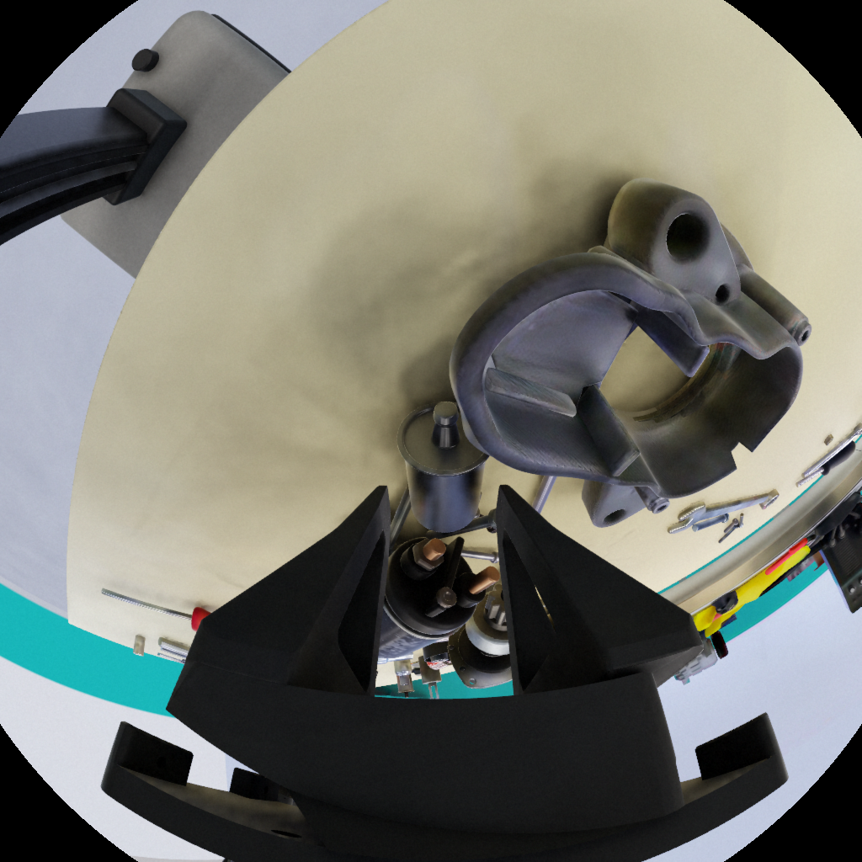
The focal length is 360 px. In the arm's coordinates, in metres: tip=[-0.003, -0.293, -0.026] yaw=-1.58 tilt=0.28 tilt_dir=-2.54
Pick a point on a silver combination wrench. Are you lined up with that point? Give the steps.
Silver combination wrench: pixel (696, 511)
Where the gripper would land: (435, 461)
Offset right in the image ≈ 0.199 m
Offset up in the image ≈ -0.098 m
Image right, in the arm's axes = (cos(yaw), sin(yaw)) = (cos(-1.58), sin(-1.58)) = (-0.009, -1.000)
Image up, in the arm's axes = (-sin(yaw), cos(yaw)) = (1.000, -0.009)
Move = offset right × image right + offset up × image up = 0.199 × (-0.009, -1.000) + (-0.098) × (1.000, -0.009) = (-0.100, -0.198) m
New position = tip + move = (-0.003, -0.293) + (-0.100, -0.198) = (-0.103, -0.491) m
Distance to move = √((-0.100)² + (-0.198)²) = 0.222 m
Lined up (within 0.02 m)? 0.222 ≥ 0.02, so no
